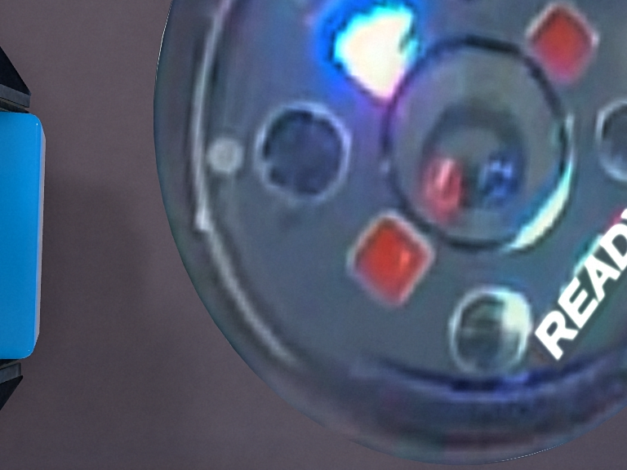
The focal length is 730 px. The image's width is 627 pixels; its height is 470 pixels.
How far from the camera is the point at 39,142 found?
0.501ft

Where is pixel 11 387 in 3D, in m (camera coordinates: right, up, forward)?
(-0.063, -0.032, 0.153)

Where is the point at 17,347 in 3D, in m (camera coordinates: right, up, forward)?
(-0.061, -0.023, 0.151)

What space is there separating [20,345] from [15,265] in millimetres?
17

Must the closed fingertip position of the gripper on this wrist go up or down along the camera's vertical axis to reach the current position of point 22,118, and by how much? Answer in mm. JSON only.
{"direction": "up", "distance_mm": 24}

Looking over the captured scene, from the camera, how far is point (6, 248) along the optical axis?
150 mm

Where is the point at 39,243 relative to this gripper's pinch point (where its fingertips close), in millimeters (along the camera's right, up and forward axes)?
(15, -2, 1)

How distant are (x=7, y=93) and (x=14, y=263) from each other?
0.035 metres

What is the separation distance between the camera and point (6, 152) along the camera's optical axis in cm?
15.0

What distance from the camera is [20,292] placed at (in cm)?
15.1

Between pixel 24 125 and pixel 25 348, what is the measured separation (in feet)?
0.152

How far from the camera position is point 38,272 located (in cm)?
16.3

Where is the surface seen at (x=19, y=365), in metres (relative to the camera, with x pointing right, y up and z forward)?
(-0.063, -0.028, 0.157)

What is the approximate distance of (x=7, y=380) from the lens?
0.152 meters

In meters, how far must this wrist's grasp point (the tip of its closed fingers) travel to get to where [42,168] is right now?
0.021

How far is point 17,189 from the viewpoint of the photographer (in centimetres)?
15.1

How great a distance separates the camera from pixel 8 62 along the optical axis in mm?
149

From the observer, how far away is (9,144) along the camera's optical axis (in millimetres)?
150
